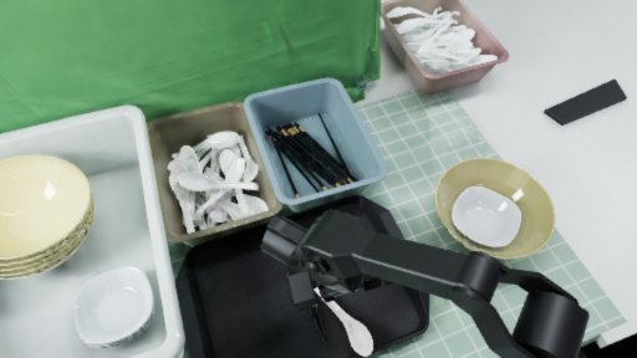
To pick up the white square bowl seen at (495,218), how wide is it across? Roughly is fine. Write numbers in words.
thirteen centimetres
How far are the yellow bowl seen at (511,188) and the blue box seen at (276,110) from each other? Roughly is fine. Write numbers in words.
fifty-three centimetres
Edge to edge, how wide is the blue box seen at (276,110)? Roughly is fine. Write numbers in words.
twenty-three centimetres
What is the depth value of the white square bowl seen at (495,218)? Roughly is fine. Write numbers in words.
ninety-one centimetres
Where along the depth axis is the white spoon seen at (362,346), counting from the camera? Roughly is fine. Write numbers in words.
seventy-seven centimetres
